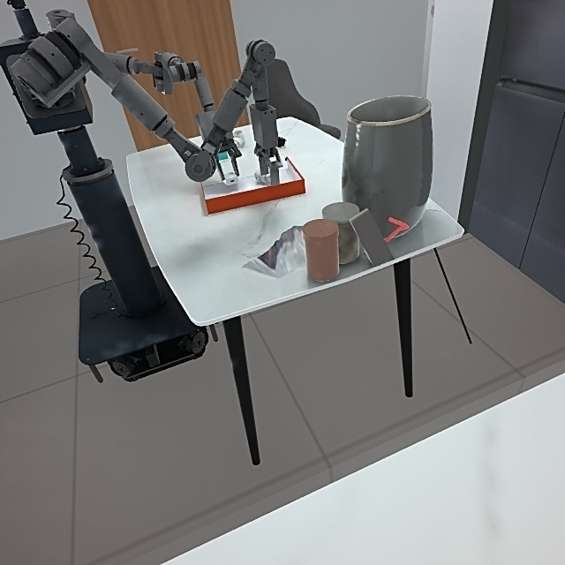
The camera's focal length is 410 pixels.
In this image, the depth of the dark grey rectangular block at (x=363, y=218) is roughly 87.0 cm.
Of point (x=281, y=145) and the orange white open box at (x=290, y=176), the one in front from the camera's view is point (x=281, y=145).
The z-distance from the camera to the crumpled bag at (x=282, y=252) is 97.3 cm.
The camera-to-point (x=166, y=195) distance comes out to 139.1 cm.
